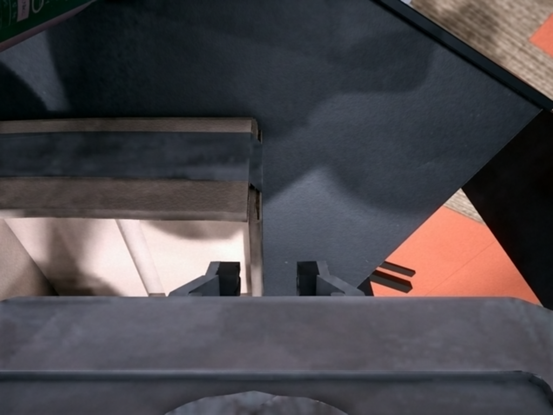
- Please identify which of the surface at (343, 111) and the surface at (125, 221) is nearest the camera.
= surface at (343, 111)
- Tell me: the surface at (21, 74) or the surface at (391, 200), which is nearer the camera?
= surface at (21, 74)
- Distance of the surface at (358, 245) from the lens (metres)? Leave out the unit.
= 0.325
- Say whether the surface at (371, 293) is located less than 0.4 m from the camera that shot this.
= No.
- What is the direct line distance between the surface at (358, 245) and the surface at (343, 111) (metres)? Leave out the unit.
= 0.135
